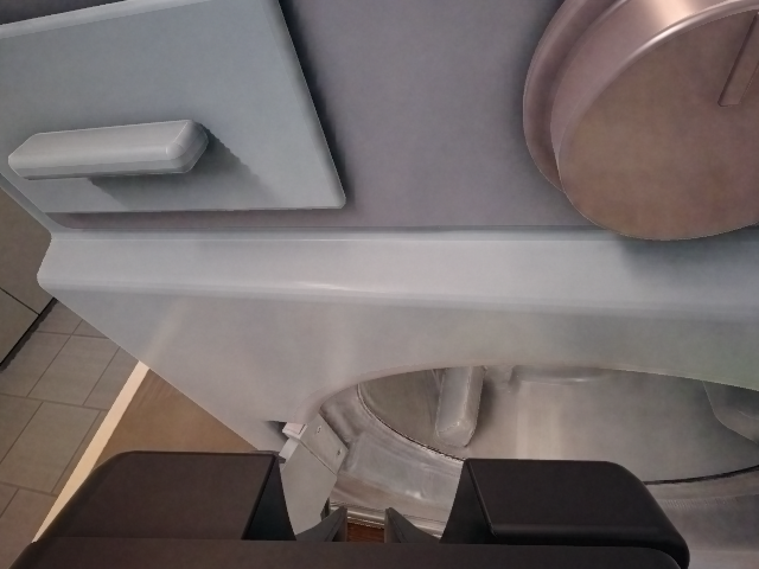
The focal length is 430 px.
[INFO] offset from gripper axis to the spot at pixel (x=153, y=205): Left by 6 cm / up by 11 cm.
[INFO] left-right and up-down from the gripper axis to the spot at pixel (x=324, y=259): Left by 1 cm / up by 9 cm.
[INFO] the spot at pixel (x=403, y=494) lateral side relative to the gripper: Right.
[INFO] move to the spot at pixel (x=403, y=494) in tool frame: Right by 2 cm / down by 14 cm / forward by 13 cm.
